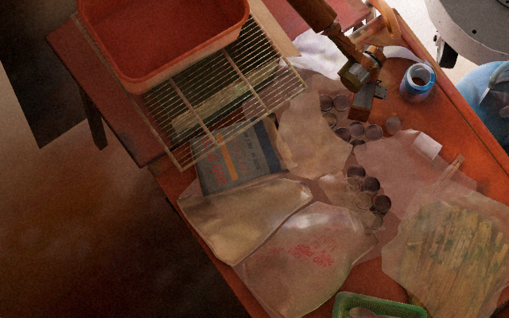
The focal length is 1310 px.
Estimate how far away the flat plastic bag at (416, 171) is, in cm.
298.9
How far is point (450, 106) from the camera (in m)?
3.044
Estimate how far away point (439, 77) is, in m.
3.051
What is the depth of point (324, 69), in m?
3.010
